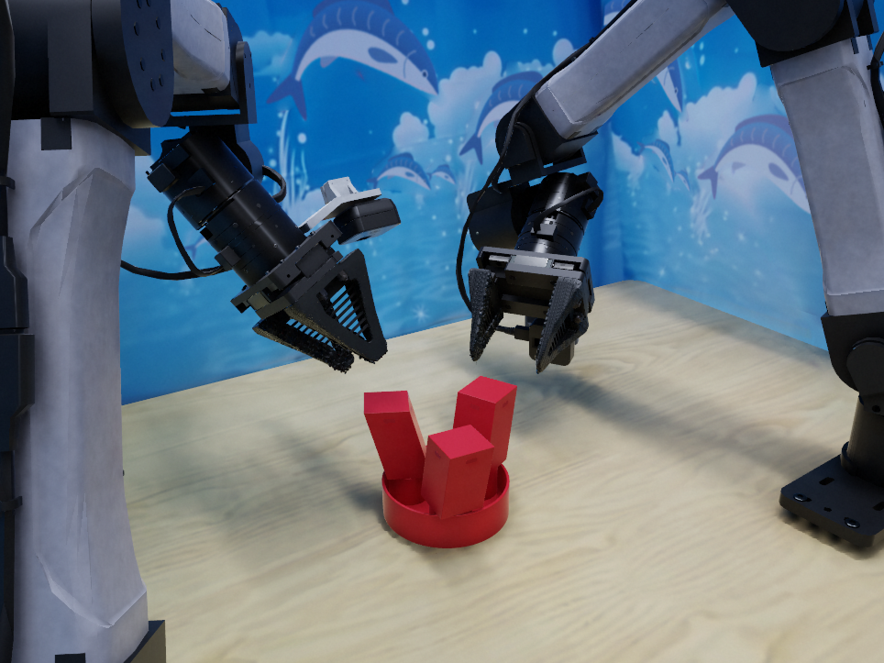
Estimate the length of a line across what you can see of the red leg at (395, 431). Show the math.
True size ~ 7.2 cm
Edges: (382, 391), (411, 478)
Size in pixels = sqrt((411 - 382)**2 + (478 - 391)**2) = 92 px
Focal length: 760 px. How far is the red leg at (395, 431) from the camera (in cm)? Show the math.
Depth = focal length * true size / size in pixels = 760 * 7.2 / 92 = 59.5 cm
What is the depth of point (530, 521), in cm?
59.9
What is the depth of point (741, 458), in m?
0.672
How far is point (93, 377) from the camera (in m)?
0.279
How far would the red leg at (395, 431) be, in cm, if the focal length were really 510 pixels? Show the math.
Depth = focal length * true size / size in pixels = 510 * 7.2 / 92 = 39.9 cm
